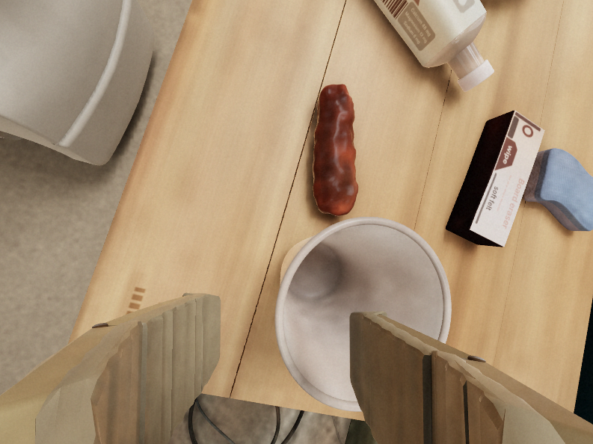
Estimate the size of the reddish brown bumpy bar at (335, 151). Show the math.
Real size ≈ 13.1 cm
Edges: (335, 84), (335, 215)
Size in pixels = 215 - 84 = 131 px
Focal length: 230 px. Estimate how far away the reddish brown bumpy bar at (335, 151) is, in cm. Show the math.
Depth = focal length * real size / size in pixels = 230 * 13.1 / 131 = 23.0 cm
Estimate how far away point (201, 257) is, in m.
0.225
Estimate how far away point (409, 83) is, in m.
0.277
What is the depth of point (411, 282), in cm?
15.8
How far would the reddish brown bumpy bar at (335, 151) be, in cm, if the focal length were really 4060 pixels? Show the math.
Depth = focal length * real size / size in pixels = 4060 * 13.1 / 131 = 406.0 cm
